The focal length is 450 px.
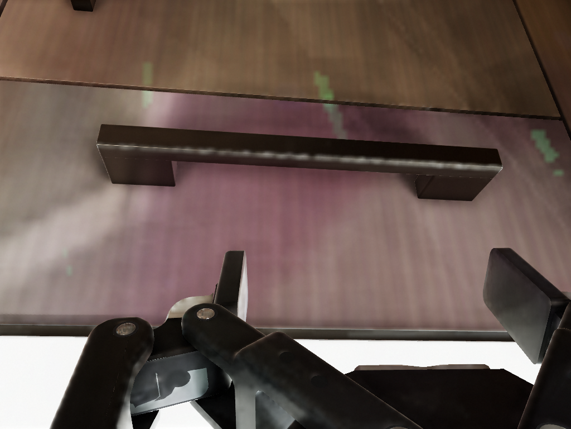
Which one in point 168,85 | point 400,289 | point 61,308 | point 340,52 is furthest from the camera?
point 340,52

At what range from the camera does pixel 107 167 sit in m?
0.23

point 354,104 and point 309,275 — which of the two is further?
point 354,104

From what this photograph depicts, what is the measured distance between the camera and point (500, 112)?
1.004ft

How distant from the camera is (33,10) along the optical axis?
0.30 m

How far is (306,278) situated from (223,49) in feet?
0.56

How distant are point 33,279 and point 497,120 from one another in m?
0.29

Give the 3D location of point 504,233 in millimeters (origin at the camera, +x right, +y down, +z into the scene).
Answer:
(126, 11, 258)

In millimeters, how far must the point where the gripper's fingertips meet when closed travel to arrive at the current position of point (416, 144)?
93

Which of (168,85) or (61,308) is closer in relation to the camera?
(61,308)

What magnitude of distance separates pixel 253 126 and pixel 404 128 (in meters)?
0.10

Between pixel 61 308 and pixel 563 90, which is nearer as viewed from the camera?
pixel 61 308

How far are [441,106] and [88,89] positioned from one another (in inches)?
8.93

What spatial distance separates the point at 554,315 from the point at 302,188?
6.05 inches

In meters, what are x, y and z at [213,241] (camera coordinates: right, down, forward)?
(-0.037, 0.014, 0.234)

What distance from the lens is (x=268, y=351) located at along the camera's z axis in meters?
0.09

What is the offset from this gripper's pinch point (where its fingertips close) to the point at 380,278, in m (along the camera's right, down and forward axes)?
(0.021, 0.017, 0.062)

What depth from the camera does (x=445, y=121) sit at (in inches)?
11.64

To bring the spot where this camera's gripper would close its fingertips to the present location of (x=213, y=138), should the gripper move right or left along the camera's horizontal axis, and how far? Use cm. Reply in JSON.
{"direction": "left", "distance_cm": 6.3}

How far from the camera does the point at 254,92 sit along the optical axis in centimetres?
28.8

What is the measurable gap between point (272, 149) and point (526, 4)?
0.954 ft

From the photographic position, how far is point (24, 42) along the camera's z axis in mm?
285

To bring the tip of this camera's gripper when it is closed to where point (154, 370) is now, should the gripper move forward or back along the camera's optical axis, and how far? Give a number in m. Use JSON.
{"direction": "back", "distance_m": 0.066}

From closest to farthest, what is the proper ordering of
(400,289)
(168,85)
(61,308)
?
(61,308) < (400,289) < (168,85)

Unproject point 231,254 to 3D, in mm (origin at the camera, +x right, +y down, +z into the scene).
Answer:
(-18, 13, 150)

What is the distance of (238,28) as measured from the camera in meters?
0.32

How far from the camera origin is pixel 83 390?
0.09 meters
